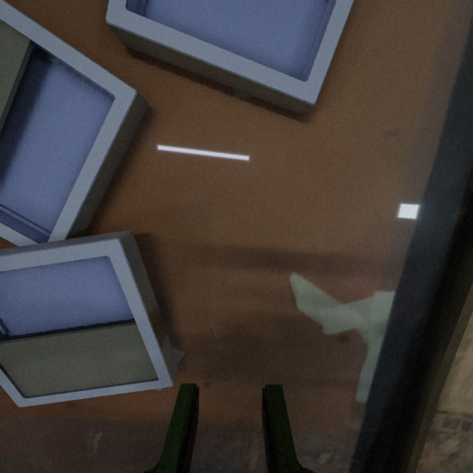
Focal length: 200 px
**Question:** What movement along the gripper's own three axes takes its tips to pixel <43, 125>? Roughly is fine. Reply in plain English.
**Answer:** Roughly 12 cm to the left, 13 cm up and 7 cm forward.

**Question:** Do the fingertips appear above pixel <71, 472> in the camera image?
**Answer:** Yes.

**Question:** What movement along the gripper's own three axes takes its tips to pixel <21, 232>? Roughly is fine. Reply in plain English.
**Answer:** Roughly 14 cm to the left, 7 cm up and 5 cm forward.

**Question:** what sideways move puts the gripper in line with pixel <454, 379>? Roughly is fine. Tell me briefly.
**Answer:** That's 17 cm to the right.

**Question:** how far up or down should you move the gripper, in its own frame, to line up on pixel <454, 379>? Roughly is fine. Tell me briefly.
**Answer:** It's 4 cm down in the gripper's frame.

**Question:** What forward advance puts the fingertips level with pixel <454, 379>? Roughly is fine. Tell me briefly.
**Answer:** Pixel <454, 379>: 5 cm.

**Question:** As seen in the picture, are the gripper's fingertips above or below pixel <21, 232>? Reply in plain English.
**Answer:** In the picture, the gripper's fingertips are below pixel <21, 232>.

